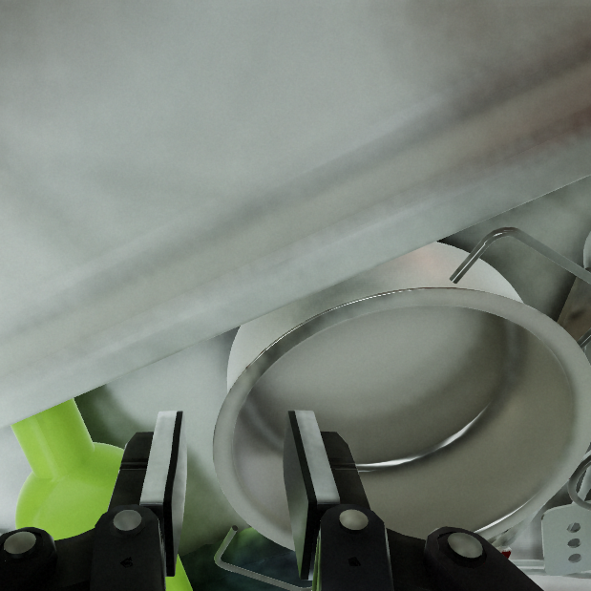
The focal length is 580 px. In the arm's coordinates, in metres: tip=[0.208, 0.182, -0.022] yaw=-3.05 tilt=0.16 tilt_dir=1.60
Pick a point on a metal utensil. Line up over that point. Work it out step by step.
Metal utensil: pixel (557, 561)
Where the gripper would land: (235, 372)
Gap right in the image ~ 0.124 m
Gap up in the image ~ -0.085 m
Image right, in the arm's axes = (cos(yaw), sin(yaw)) = (cos(-3.05), sin(-3.05)) = (-0.996, -0.091)
Image up, in the arm's axes = (-sin(yaw), cos(yaw)) = (0.091, -0.996)
Move = gap right * image right + gap up * image up = 0.124 * (-0.996, -0.091) + (-0.085) * (0.091, -0.996) = (-0.131, 0.073) m
New position = tip + move = (0.208, 0.182) + (-0.131, 0.073) = (0.077, 0.255) m
Distance to move = sqrt((-0.131)**2 + 0.073**2) = 0.150 m
Already lined up (within 0.02 m)? 0.150 >= 0.02, so no
